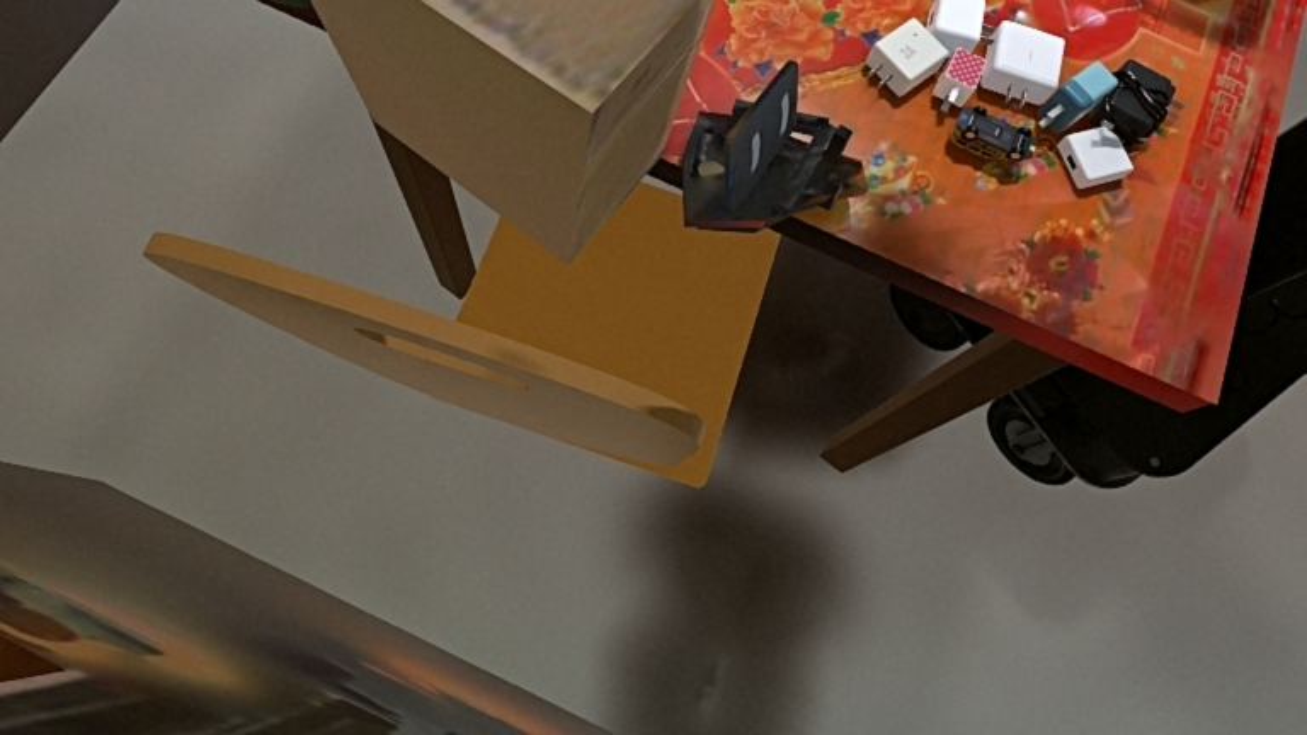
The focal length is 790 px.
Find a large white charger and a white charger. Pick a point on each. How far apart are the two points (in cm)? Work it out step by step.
Large white charger: at (1028, 77), depth ≈ 65.5 cm
White charger: at (1101, 153), depth ≈ 65.3 cm
Gap in the image plane ≈ 8.8 cm
Depth gap = 65.5 − 65.3 = 0.2 cm
Distance = √(gap in the image plane² + depth gap²) = √(8.8² + 0.2²) = 8.8 cm
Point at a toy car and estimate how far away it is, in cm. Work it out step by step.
Pixel: (1001, 136)
Edges: (956, 119), (1032, 154)
Size in the image = √((1032 − 956)² + (154 − 119)²) = 84 px
Actual size ≈ 6.8 cm
Depth = focal length × actual size / size in the image = 790 × 6.8 / 84 = 64.0 cm
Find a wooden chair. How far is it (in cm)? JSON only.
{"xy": [584, 346], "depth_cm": 93.0}
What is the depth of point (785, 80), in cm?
54.4
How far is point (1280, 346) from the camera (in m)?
1.088
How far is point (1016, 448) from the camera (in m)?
1.300
